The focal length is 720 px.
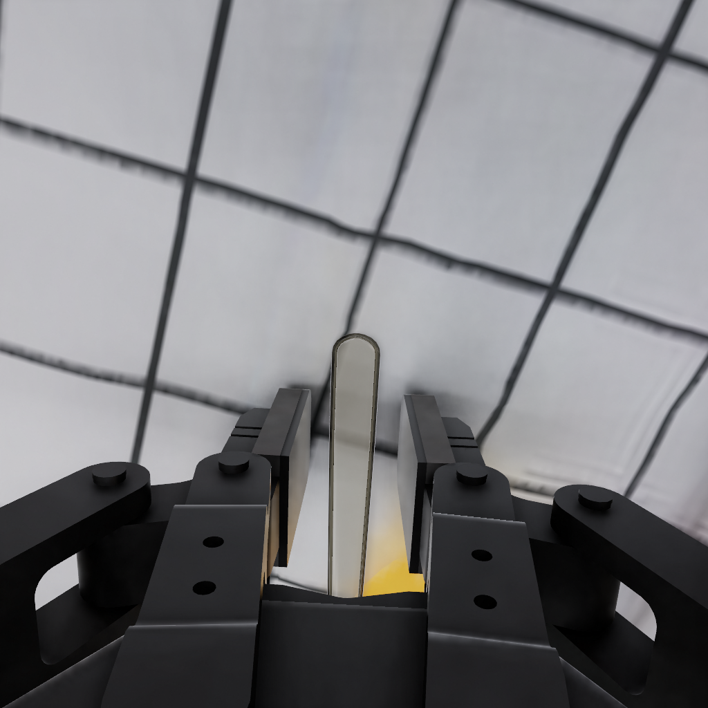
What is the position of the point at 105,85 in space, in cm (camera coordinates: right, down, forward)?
(-4.5, -4.9, 13.1)

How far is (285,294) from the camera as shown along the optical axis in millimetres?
149

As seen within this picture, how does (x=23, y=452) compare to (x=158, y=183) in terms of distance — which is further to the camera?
(x=23, y=452)

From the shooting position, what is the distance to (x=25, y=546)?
0.09 m

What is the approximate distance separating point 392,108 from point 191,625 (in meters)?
0.10

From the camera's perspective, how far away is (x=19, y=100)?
0.13 m

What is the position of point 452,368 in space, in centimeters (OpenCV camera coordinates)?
(2.1, 0.3, 15.6)

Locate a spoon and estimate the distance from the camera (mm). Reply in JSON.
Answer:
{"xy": [347, 523], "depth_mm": 172}

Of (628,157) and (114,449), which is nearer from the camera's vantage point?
(628,157)

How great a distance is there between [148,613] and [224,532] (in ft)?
0.05

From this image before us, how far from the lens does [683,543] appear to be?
9.9 centimetres

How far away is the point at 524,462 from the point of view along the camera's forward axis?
167mm

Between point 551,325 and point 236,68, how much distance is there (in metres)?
0.08

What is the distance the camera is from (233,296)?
149 mm

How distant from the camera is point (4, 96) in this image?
0.13 m

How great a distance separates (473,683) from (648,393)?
0.368 feet

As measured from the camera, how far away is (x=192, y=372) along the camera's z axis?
0.519 feet

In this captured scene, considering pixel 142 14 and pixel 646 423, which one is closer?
pixel 142 14
